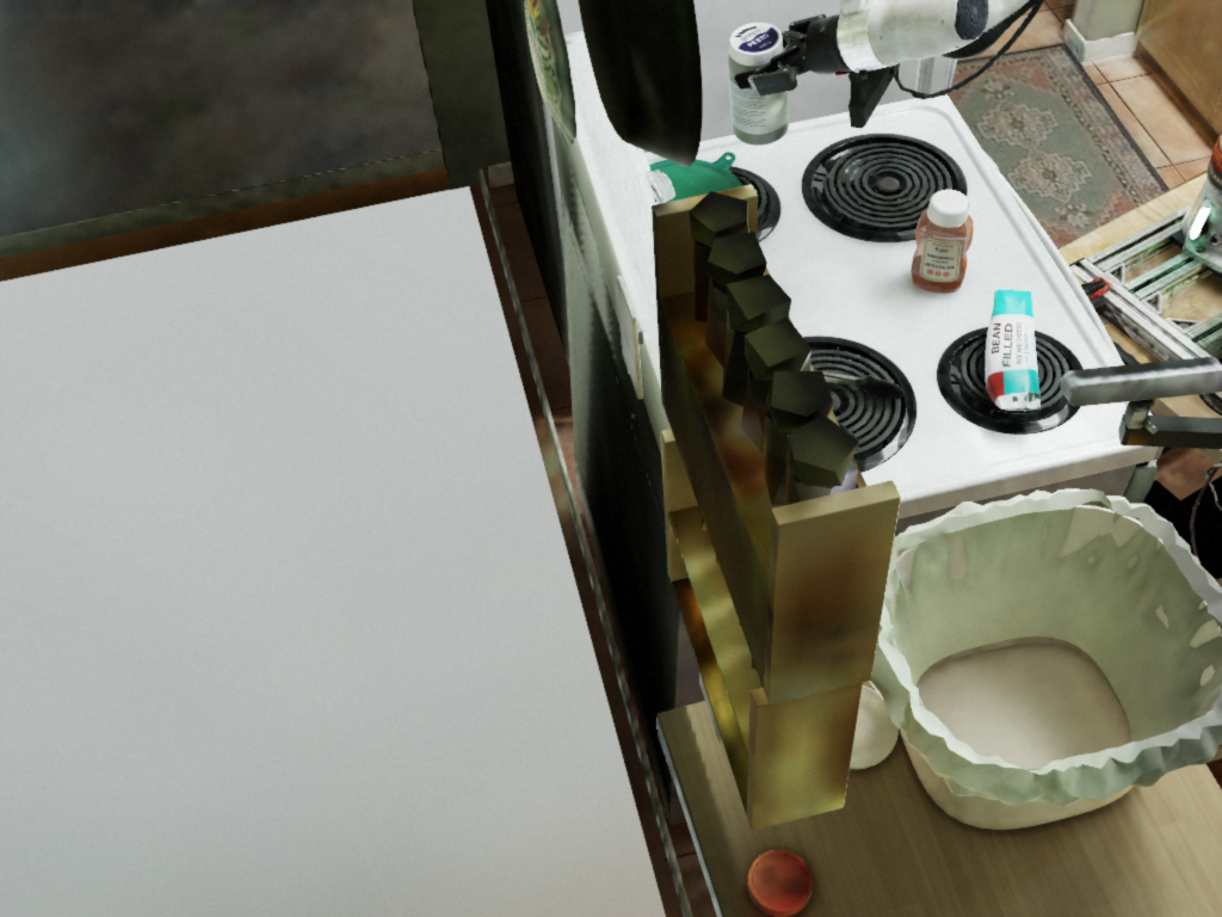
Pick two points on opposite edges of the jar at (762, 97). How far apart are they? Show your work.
Real span: about 8.1 cm
Edge pixels: (730, 100), (787, 95)
Span in the image = sqrt((787 - 730)^2 + (100 - 95)^2) = 57 px
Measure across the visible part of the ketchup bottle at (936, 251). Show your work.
Real span: about 6.8 cm
Edge pixels: (916, 249), (966, 255)
Span in the image = sqrt((966 - 916)^2 + (255 - 249)^2) = 50 px
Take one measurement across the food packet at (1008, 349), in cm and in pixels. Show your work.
Real span: about 6.3 cm
Edge pixels: (985, 349), (1035, 349)
Span in the image = 1035 - 985 = 50 px
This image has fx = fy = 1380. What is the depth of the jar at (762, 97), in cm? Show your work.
Distance from the camera = focal length * real span / span in the image = 1380 * 8.1 / 57 = 196.1 cm
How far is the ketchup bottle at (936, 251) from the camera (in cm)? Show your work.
Distance from the camera = focal length * real span / span in the image = 1380 * 6.8 / 50 = 187.7 cm
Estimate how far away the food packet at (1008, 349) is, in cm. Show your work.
Distance from the camera = focal length * real span / span in the image = 1380 * 6.3 / 50 = 173.9 cm
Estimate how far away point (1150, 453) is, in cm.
176.2
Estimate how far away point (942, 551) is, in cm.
143.8
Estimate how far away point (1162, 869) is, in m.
1.406
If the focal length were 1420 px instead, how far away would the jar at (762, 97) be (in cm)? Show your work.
Distance from the camera = focal length * real span / span in the image = 1420 * 8.1 / 57 = 201.8 cm
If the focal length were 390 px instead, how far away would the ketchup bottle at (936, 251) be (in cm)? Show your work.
Distance from the camera = focal length * real span / span in the image = 390 * 6.8 / 50 = 53.0 cm
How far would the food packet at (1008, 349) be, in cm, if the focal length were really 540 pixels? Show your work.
Distance from the camera = focal length * real span / span in the image = 540 * 6.3 / 50 = 68.0 cm
